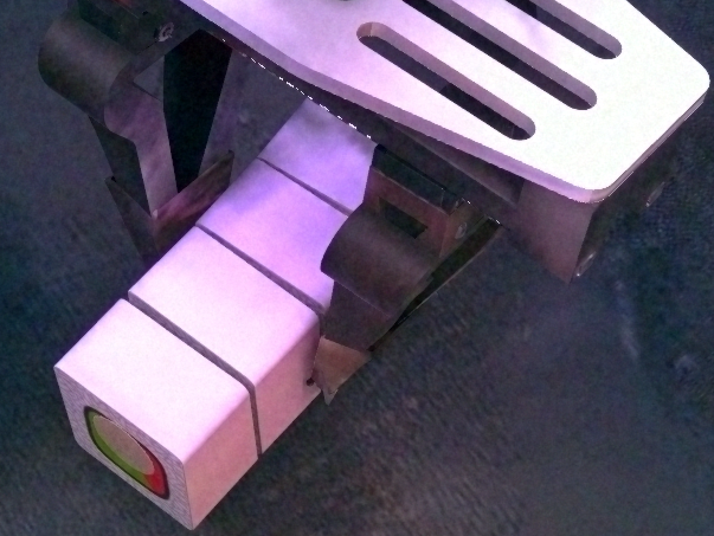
1. Quick one: depth of the point at [220, 437]?
48.3 centimetres
2. What distance separates the point at [290, 395] from the camera?
50.5 centimetres
3. Depth-wise, which is further back, the point at [192, 59] or the point at [404, 89]?
the point at [192, 59]
